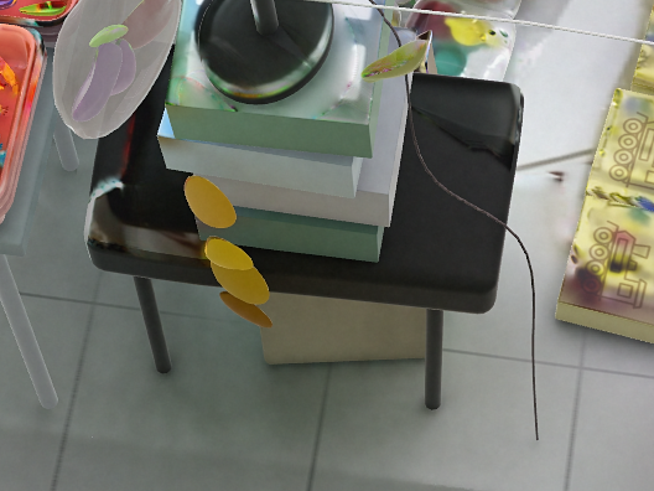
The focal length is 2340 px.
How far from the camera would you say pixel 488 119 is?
2509 millimetres

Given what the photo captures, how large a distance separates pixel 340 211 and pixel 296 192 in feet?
0.176

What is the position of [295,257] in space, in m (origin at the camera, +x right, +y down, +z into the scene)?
(-0.033, 0.012, 2.446)

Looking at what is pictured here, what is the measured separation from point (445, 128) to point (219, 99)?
41.2 centimetres

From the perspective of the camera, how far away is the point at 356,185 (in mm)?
2287

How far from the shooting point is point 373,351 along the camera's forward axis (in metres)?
2.813

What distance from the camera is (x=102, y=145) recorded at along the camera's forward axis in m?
2.505

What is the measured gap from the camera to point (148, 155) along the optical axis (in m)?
2.498

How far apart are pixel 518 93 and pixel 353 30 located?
1.295ft

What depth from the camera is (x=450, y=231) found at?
2448 millimetres

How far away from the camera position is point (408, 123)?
2.511m

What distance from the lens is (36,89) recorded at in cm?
237.0

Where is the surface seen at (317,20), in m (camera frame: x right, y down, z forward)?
(-0.009, -0.208, 2.163)

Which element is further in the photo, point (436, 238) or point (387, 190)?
point (436, 238)

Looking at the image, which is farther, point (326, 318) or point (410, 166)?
point (326, 318)

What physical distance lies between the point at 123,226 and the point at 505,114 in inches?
16.78

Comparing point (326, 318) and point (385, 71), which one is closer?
point (385, 71)
